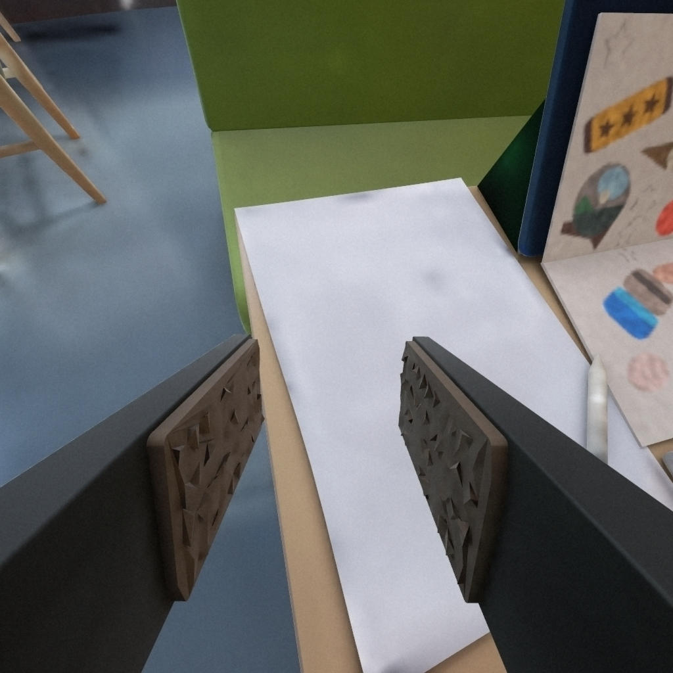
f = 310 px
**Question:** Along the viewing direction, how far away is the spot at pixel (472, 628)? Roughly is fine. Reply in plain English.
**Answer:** In this image, the depth of the spot at pixel (472, 628) is roughly 6 inches.

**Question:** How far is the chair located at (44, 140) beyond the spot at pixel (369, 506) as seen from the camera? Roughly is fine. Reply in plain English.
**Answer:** The depth gap between the spot at pixel (369, 506) and the farther chair located at (44, 140) is 29 inches.

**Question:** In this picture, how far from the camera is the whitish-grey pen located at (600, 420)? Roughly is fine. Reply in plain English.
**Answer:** Measured from the camera, the whitish-grey pen located at (600, 420) is 8 inches away.

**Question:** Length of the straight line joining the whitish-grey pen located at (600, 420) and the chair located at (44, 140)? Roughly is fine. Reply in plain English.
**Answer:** As the crow flies, the whitish-grey pen located at (600, 420) to the chair located at (44, 140) is 54 inches.

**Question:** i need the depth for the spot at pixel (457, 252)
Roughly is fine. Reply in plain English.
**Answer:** Seen from the camera, the spot at pixel (457, 252) lies at a depth of 10 inches.

